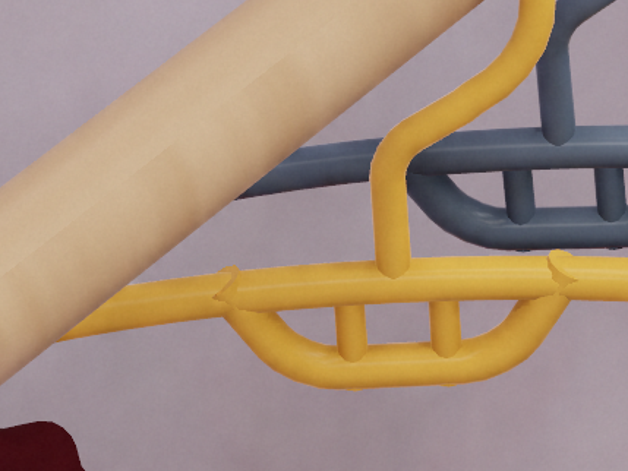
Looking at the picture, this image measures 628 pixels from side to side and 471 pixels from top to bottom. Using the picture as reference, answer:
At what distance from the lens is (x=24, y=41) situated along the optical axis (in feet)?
4.026

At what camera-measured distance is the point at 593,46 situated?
134.3 cm

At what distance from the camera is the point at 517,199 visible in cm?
107.1

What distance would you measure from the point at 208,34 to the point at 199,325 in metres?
0.347

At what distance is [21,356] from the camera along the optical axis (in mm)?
909

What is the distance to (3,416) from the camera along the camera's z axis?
1274 mm

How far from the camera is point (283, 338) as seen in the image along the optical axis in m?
1.038

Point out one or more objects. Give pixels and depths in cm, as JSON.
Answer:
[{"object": "yellow clothes hanger", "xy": [593, 280], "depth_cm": 102.8}]

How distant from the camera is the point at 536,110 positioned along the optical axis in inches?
52.79

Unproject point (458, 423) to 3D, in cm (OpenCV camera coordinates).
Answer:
(3.7, 4.8, 137.4)

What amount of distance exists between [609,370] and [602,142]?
34.4 centimetres

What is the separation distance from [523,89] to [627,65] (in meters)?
0.033

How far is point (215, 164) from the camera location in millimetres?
940

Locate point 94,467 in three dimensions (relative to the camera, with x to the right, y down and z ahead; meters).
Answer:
(-0.053, 0.056, 1.300)
